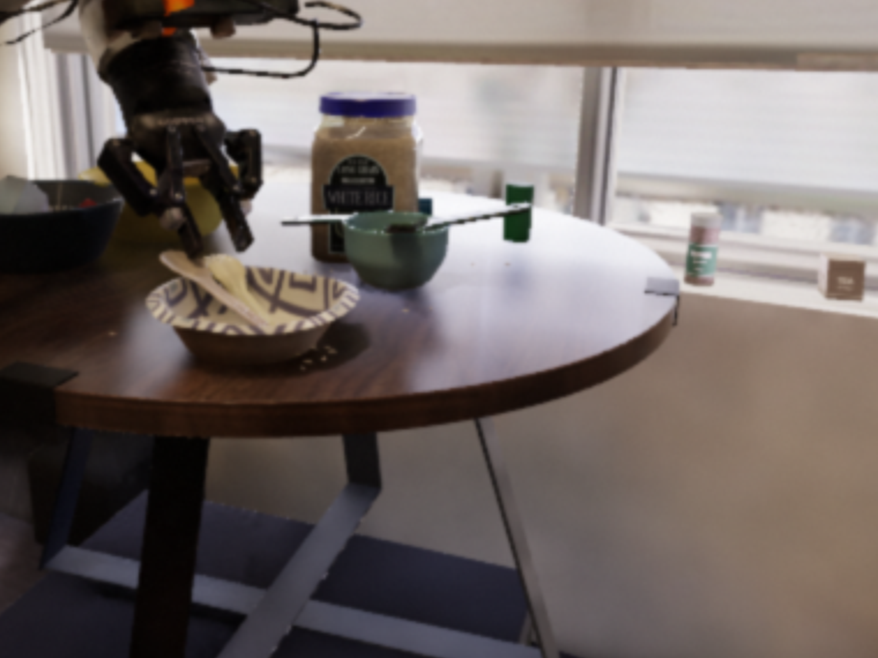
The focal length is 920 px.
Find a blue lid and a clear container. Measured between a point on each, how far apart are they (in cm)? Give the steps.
Blue lid: pixel (377, 102), depth ≈ 82.6 cm
Clear container: pixel (338, 185), depth ≈ 84.7 cm
Gap in the image plane ≈ 8.1 cm
Depth gap = 84.7 - 82.6 = 2.1 cm
Distance = sqrt(gap in the image plane^2 + depth gap^2) = sqrt(8.1^2 + 2.1^2) = 8.4 cm
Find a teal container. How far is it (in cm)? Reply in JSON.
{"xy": [375, 257], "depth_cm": 76.2}
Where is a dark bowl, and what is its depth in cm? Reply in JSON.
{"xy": [51, 232], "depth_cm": 79.1}
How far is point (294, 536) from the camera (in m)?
1.200
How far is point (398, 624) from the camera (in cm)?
102.3
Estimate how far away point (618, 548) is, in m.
1.641
